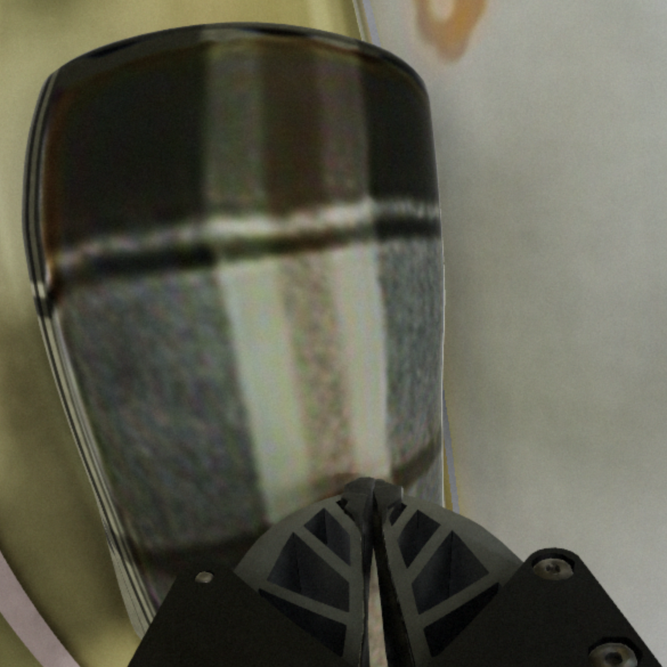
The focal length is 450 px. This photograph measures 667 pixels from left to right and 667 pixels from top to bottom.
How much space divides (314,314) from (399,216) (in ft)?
0.12

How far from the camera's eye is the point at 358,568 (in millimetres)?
63

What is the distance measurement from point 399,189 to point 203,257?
0.06 metres

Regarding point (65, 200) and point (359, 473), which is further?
point (359, 473)

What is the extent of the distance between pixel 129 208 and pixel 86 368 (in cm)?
3.9

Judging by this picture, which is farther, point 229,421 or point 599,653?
point 229,421

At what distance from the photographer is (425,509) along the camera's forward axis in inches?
3.35

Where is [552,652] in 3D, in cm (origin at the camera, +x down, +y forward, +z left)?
(3.2, 3.4, -2.1)

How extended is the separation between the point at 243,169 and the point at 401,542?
0.08m

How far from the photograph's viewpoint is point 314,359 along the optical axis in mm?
108

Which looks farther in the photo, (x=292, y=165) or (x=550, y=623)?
(x=292, y=165)

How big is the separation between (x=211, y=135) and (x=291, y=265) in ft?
0.12

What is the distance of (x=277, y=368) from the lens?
0.343ft

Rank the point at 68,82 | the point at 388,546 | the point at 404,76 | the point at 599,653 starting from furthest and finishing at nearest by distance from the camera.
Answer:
the point at 404,76 > the point at 68,82 > the point at 388,546 > the point at 599,653

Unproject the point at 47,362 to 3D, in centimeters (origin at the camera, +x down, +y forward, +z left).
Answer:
(1.0, 13.0, 9.4)

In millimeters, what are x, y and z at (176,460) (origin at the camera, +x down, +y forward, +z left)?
(30, 100, 37)

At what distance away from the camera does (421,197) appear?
0.13 meters

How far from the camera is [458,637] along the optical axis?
0.04m

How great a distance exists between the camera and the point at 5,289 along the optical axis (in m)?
0.12

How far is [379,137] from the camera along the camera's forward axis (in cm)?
11.2

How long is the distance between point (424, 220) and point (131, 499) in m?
0.11

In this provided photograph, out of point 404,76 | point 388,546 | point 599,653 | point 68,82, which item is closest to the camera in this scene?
point 599,653

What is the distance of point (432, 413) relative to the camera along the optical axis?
146mm
